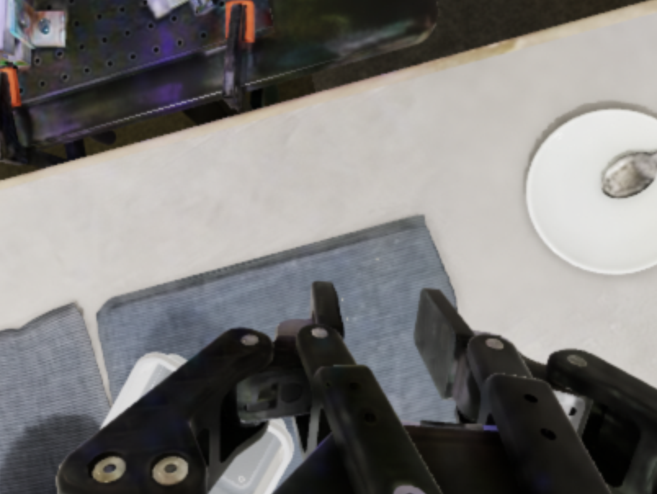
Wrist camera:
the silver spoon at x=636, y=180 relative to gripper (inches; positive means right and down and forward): (+10, +0, +10)
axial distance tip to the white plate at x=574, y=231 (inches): 9
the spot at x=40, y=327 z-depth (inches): 18
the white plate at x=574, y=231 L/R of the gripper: right
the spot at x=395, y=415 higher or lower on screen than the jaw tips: lower
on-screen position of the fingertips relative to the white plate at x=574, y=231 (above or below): below
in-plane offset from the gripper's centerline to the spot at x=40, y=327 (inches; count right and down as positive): (-11, +6)
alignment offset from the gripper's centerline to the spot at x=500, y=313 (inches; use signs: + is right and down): (+6, +4)
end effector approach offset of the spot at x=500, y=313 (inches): 9
